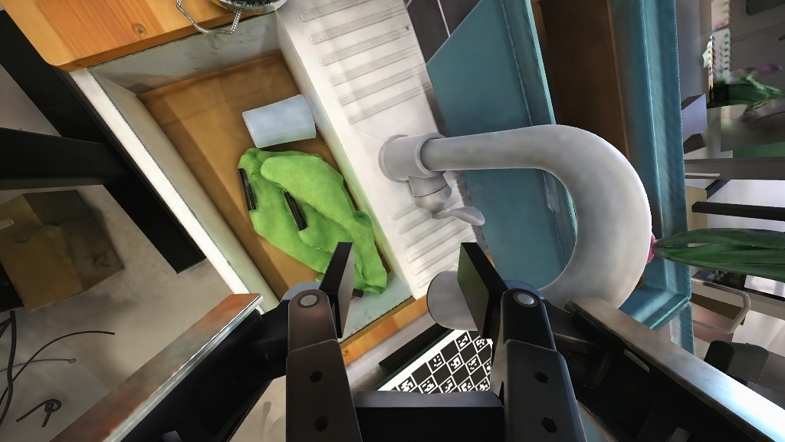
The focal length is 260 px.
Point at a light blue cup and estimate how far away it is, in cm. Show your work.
Position in the image: (267, 123)
Endpoints: (250, 134), (311, 114)
Span in pixels = √((311 - 250)² + (134 - 114)²) = 64 px
Physical span ≈ 6.8 cm
Depth = focal length × physical span / span in pixels = 260 × 6.8 / 64 = 27.6 cm
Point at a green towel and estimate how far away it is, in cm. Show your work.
Position in the image: (318, 200)
Endpoints: (238, 163), (377, 251)
Span in pixels = √((377 - 238)² + (251 - 163)²) = 165 px
Physical span ≈ 18.9 cm
Depth = focal length × physical span / span in pixels = 260 × 18.9 / 165 = 29.8 cm
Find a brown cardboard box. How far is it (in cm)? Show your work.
Position in the image: (52, 250)
Endpoints: (22, 193), (77, 293)
Span in pixels = √((77 - 22)² + (293 - 193)²) = 114 px
Physical span ≈ 21.4 cm
Depth = focal length × physical span / span in pixels = 260 × 21.4 / 114 = 48.8 cm
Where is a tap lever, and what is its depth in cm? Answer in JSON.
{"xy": [435, 207], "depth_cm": 23.9}
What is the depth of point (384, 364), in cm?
29.3
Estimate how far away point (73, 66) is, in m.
0.19
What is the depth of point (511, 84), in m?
0.15
